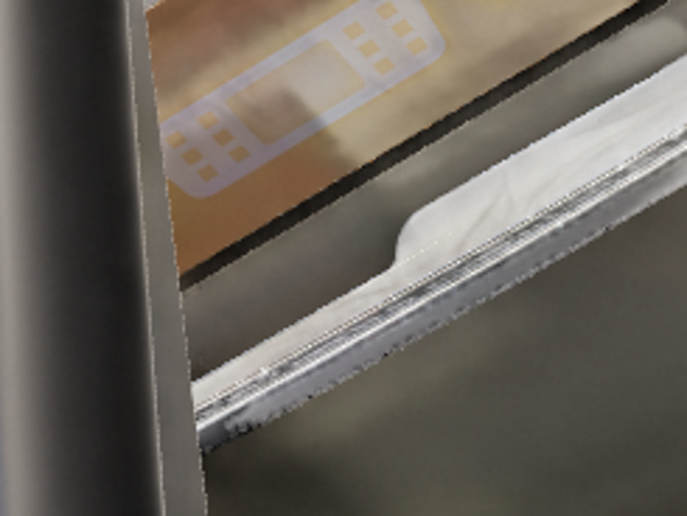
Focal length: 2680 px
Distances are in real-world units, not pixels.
As the crow flies, pixel (200, 110) to pixel (506, 46) is 95 mm.
As the crow flies, pixel (458, 68) to pixel (141, 444) is 595 mm.
As the crow flies, pixel (447, 234) to pixel (301, 461) is 123 mm.
Pixel (141, 444) sits 230 mm from the camera.
